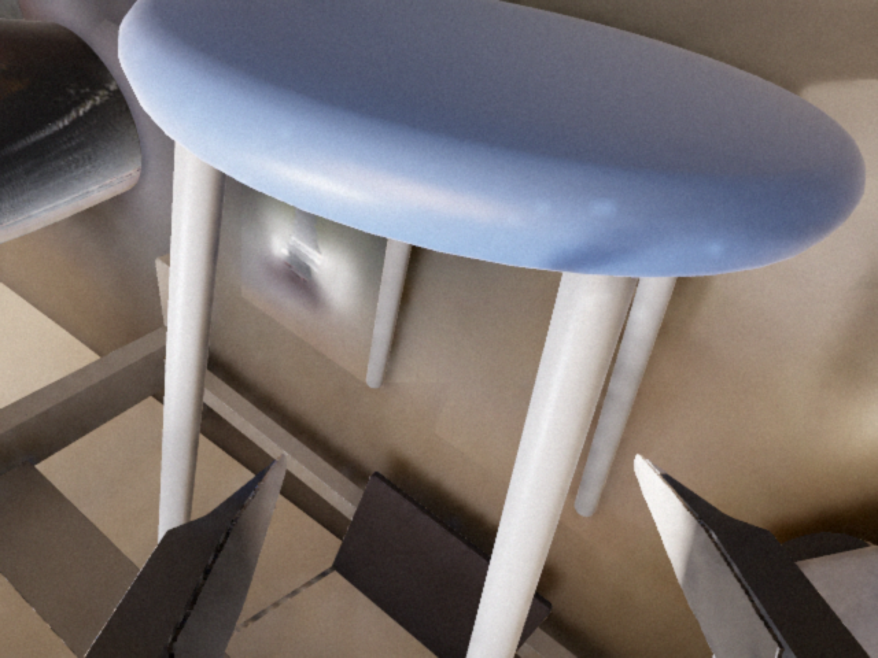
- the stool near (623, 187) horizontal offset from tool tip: 4.1 cm right.
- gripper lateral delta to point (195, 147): 7.8 cm left.
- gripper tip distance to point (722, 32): 34.6 cm.
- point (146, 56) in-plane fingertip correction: 9.7 cm left / 9.8 cm up.
